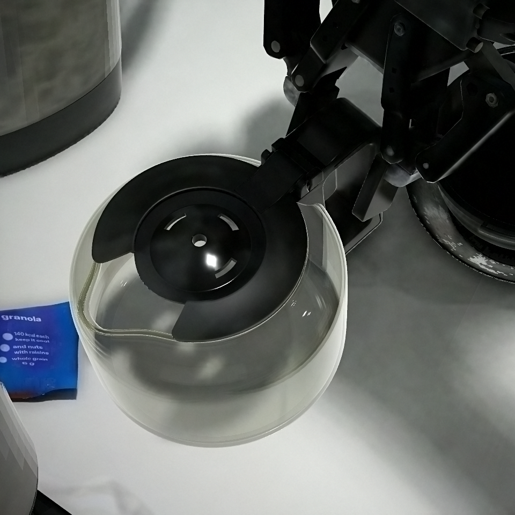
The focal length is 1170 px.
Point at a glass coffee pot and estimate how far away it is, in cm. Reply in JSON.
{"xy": [204, 353], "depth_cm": 48.8}
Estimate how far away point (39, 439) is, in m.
0.563
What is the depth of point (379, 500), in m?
0.549
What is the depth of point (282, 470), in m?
0.556
